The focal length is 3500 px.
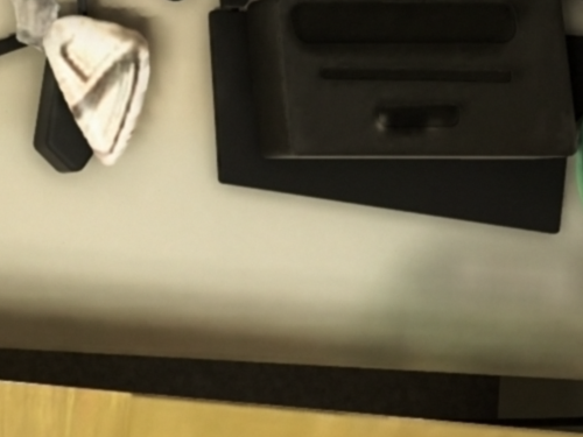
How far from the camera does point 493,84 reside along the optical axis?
203.1 cm

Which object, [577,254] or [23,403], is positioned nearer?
[23,403]

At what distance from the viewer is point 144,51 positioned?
1.968m

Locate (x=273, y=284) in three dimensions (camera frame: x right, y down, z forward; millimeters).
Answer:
(-11, 39, 2045)

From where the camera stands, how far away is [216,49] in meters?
2.024

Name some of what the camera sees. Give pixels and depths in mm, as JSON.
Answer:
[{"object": "black case", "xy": [499, 93], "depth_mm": 2033}]

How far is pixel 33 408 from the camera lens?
1805 millimetres

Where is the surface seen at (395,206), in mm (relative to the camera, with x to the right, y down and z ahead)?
(62, -7, 2064)

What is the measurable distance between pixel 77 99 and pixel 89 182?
67mm

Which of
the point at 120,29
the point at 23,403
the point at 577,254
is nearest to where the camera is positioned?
the point at 23,403

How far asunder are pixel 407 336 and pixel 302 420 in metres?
0.227

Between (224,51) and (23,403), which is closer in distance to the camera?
(23,403)

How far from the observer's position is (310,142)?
1.990 meters

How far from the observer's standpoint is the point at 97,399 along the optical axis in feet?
5.964

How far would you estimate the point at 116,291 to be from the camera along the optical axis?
200.9cm

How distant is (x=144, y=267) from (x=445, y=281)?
19.0 centimetres

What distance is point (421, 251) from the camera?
6.820ft

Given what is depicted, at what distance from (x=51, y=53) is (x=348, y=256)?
0.756 ft
